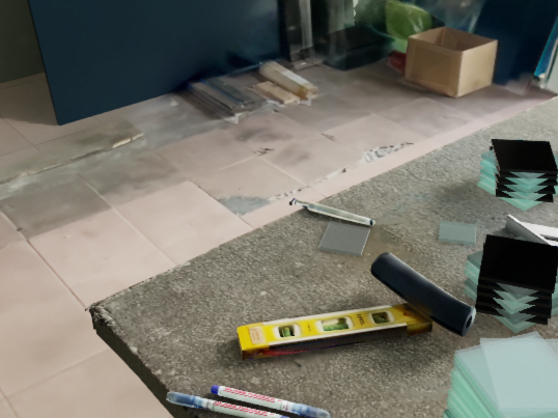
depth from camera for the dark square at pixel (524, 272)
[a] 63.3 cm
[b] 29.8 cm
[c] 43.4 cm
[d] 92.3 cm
[d] 92.3 cm
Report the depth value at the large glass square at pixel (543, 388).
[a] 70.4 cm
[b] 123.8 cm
[a] 70.4 cm
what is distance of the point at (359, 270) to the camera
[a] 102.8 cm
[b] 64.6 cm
[a] 102.8 cm
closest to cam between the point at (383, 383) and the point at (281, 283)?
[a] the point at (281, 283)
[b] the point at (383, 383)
[b] the point at (383, 383)
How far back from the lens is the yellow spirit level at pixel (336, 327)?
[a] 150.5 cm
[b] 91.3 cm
[b] 91.3 cm
